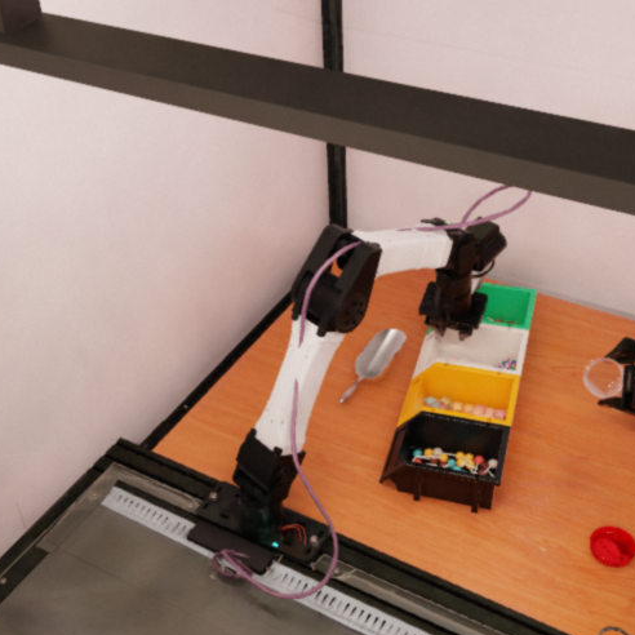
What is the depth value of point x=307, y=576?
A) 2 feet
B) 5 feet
B

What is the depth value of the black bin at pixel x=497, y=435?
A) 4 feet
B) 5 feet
B

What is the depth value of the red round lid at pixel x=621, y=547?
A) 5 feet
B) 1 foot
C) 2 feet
A

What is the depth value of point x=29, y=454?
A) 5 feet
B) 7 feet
A

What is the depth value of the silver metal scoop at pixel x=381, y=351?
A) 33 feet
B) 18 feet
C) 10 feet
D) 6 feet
D

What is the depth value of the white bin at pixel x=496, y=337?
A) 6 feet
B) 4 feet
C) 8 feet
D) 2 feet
A

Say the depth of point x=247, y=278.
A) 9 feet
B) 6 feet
B

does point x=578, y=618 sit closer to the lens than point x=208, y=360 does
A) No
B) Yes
B

